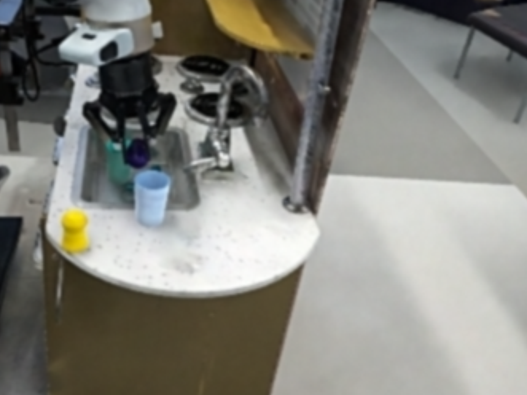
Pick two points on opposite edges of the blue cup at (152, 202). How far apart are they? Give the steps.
Actual size ≈ 7.7 cm
Opposite edges: (152, 170), (152, 226)
Size in the image = 226 − 170 = 56 px
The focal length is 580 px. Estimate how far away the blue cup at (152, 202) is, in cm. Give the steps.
Distance from the camera = focal length × actual size ÷ size in the image = 580 × 7.7 ÷ 56 = 79.8 cm
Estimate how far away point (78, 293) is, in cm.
87.9
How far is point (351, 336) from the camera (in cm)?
142.9
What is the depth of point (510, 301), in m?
1.63
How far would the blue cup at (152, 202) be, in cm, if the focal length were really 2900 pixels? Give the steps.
Distance from the camera = focal length × actual size ÷ size in the image = 2900 × 7.7 ÷ 56 = 398.8 cm
